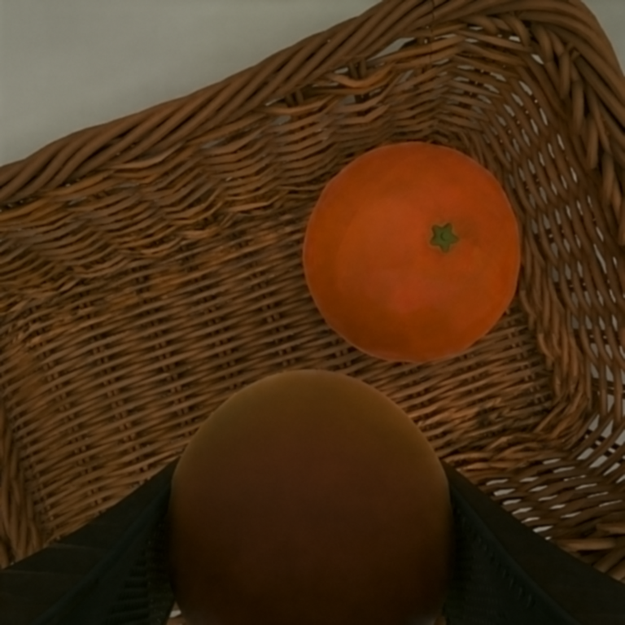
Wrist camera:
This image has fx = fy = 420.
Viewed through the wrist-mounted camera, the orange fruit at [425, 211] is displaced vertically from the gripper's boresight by 0.073 m up.
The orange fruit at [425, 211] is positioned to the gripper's right.
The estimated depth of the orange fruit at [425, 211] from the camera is 0.117 m.
